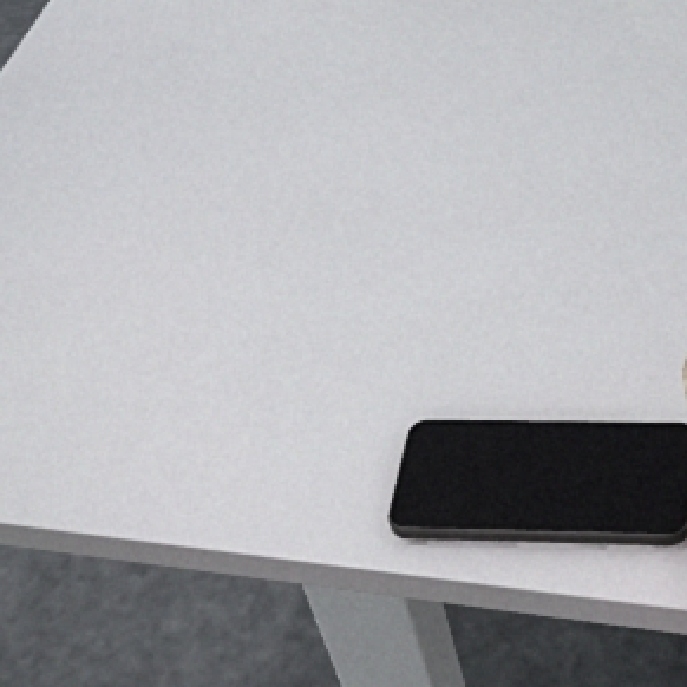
(1) What distance separates the phone located at (577, 482) from the camera? Give it in centimeters.
Solution: ~87.0 centimetres
(2) How far away does the surface at (178, 76) sit from the point where this was shot? Give it in centimeters.
Solution: ~124.7 centimetres
(3) In terms of distance to the camera, which is greater: the surface at (251, 27) or the surface at (123, 369)?
Solution: The surface at (251, 27)
(4) Measured from the camera, is the surface at (86, 36) farther than the surface at (520, 161)? Yes or no?
Solution: Yes
(5) Estimate how far from the lens the surface at (640, 46) is. Give it in centimeters.
Solution: ~115.8 centimetres
